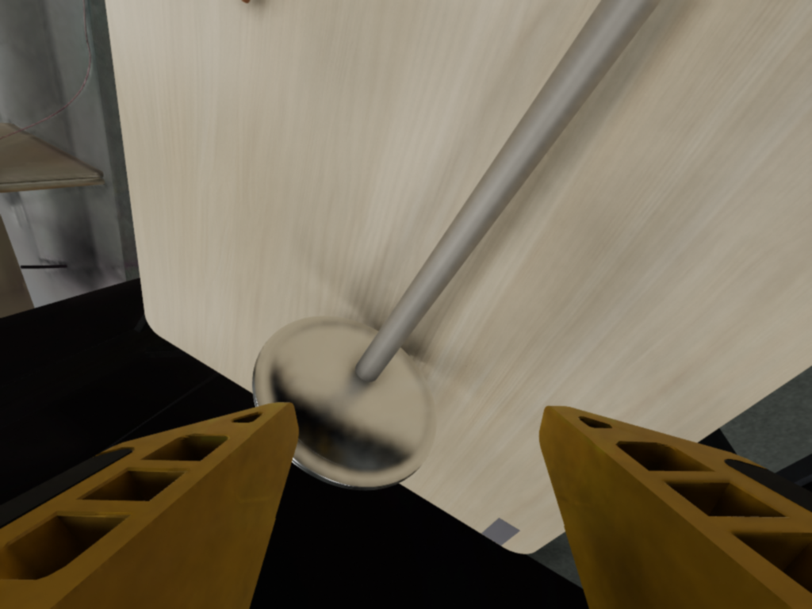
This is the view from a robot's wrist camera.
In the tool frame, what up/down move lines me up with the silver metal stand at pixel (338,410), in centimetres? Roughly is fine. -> down by 8 centimeters
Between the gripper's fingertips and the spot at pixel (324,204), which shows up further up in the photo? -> the spot at pixel (324,204)
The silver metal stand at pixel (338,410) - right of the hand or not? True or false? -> false
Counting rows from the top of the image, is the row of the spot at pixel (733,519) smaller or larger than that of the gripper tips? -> larger
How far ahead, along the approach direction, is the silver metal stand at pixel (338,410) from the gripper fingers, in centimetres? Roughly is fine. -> 9 centimeters
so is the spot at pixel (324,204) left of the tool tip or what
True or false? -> true
